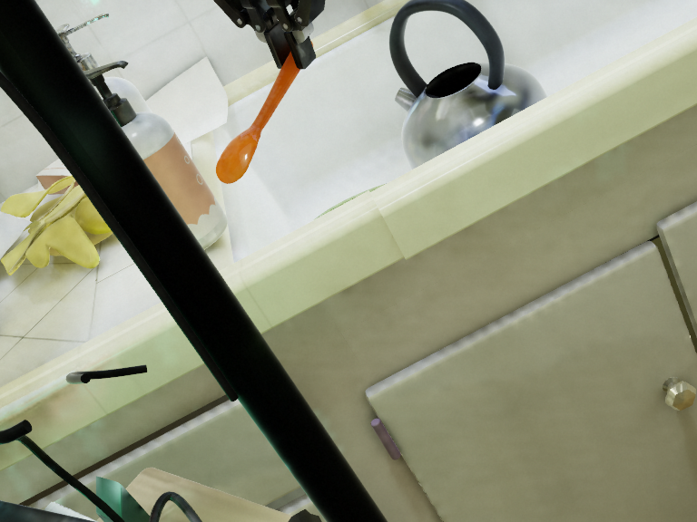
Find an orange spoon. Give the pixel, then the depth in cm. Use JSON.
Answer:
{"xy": [239, 153], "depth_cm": 81.4}

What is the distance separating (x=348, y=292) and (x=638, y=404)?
1.024ft

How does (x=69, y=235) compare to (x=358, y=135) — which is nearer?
(x=69, y=235)

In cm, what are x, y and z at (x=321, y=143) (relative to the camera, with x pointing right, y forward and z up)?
(-3.5, 128.6, 15.6)

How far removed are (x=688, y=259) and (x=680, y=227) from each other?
0.035 m

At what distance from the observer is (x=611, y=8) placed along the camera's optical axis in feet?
4.162

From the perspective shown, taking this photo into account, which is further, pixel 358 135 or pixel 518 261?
pixel 358 135

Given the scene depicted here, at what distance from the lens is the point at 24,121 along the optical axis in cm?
126.2

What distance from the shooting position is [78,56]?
95.5 centimetres

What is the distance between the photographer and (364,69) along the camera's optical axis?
1.263m

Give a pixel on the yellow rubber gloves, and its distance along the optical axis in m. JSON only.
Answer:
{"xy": [63, 226], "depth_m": 0.987}

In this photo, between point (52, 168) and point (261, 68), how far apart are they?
29.5 centimetres

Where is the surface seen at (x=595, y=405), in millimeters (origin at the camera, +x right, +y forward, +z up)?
(233, 910, -137)

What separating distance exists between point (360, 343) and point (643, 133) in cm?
30.0

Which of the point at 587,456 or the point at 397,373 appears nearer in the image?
the point at 397,373

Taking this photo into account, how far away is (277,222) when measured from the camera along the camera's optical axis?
1.165m

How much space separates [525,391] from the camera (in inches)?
34.95

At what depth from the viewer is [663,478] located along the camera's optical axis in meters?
0.968

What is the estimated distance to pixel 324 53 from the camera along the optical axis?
1.257 metres
